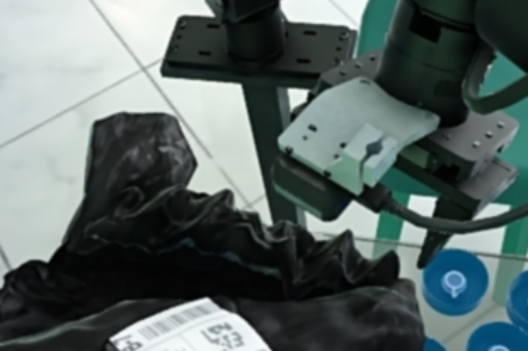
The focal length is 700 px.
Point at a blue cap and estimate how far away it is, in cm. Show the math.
Location: (444, 284)
Endpoints: (421, 282), (488, 282)
Size in the image = 488 - 421 = 67 px
Real size: about 5.9 cm
Depth = focal length * real size / size in the image = 700 * 5.9 / 67 = 61.6 cm
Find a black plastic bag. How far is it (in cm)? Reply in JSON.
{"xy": [190, 294], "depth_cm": 65.5}
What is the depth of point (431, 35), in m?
0.352
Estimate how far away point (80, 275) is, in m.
0.676
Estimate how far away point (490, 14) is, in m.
0.305
